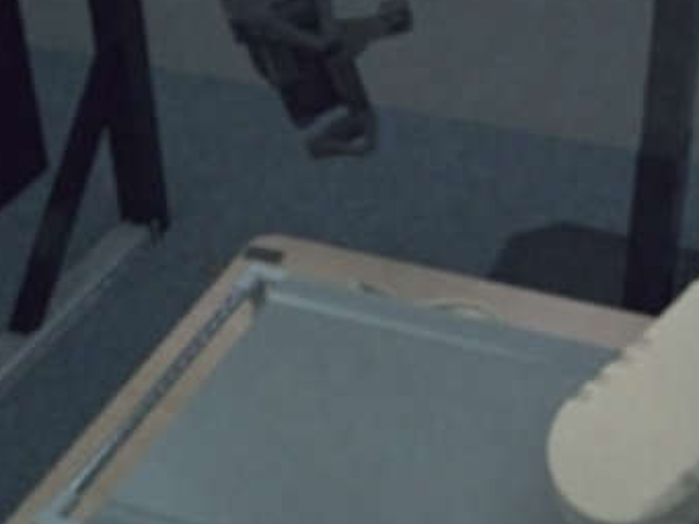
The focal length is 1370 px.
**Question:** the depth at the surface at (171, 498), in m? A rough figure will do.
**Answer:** about 0.8 m

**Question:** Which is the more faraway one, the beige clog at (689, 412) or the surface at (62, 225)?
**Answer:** the surface at (62, 225)

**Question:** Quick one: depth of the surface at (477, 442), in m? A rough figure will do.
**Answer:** about 0.9 m

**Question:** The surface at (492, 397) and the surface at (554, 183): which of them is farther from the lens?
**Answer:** the surface at (554, 183)

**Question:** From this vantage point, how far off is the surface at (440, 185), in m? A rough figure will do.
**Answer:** about 2.6 m

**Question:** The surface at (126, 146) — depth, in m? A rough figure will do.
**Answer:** about 2.4 m

